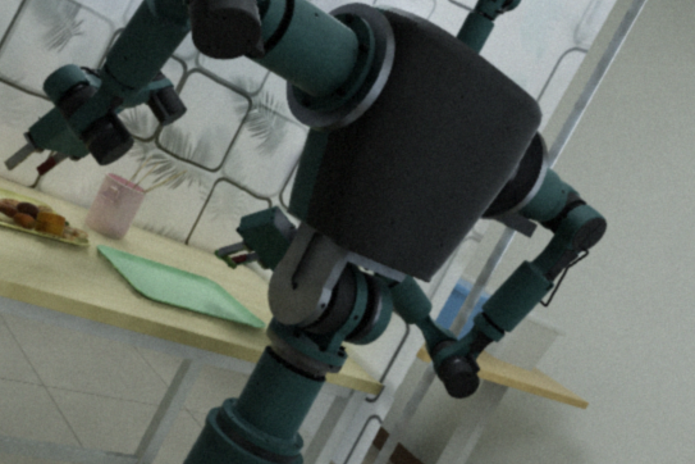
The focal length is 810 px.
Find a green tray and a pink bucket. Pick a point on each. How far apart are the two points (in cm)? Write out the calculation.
Green tray: pixel (170, 287), depth: about 151.8 cm
Pink bucket: pixel (111, 222), depth: about 163.1 cm
Offset across the image: about 18.2 cm
Depth offset = 163.1 - 151.8 = 11.3 cm
Distance = sqrt(offset across the image^2 + depth offset^2) = sqrt(18.2^2 + 11.3^2) = 21.4 cm
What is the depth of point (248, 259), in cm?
152.1
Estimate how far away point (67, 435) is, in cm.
241.2
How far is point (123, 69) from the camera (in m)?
1.024
